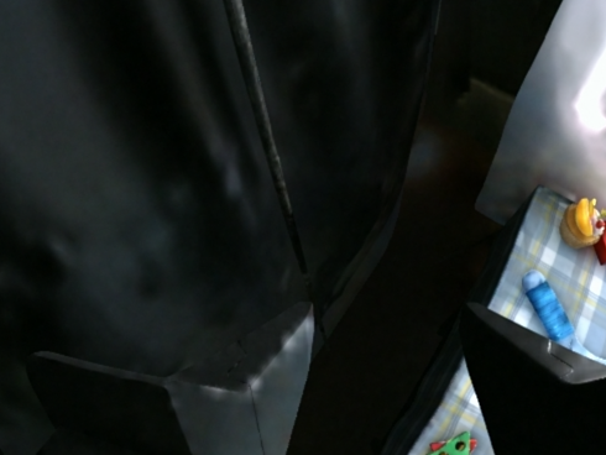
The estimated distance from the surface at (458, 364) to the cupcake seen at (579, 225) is 24.7cm.
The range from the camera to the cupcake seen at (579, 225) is 36.7cm.
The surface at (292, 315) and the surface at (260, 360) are 2.7cm apart.
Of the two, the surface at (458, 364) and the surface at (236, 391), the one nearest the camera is the surface at (236, 391).
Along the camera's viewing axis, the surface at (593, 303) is 36.0cm out.
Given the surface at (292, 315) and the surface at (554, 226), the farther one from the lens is the surface at (554, 226).
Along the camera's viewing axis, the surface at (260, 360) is 6.6cm out.
